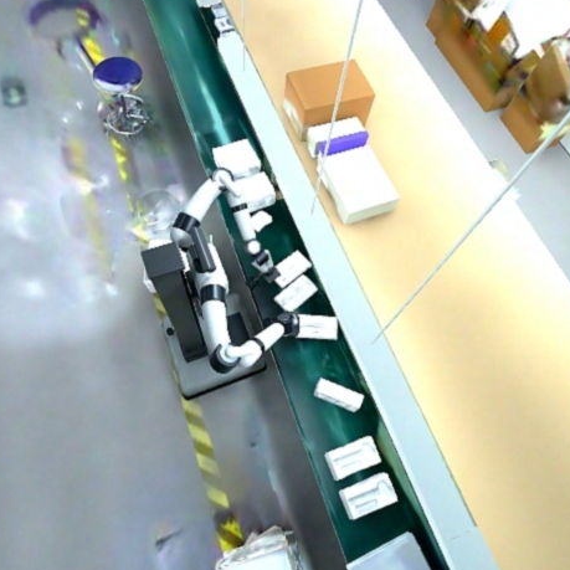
For the log: distance between the white moulded tray at (323, 323) and the stool at (121, 90)? Answer: 2.0 m
How far away does the purple block at (345, 142) sit from the point where this was shot? Answer: 1.6 m
Compute the depth of the long white box at (376, 194) in camera coordinates. Answer: 1.6 m
i need the depth for the white moulded tray at (323, 323) Answer: 1.9 m
How much distance separates the camera from the point at (400, 142)? Answer: 1.8 m
Is it the case that the point at (417, 568) is closer to the camera than the stool at (121, 90)? Answer: yes
How far from the camera would you say the point at (525, 242) is? Answer: 1.6 m
Which sits further from the lens, the point at (491, 258) or the point at (518, 555)? Answer: the point at (491, 258)
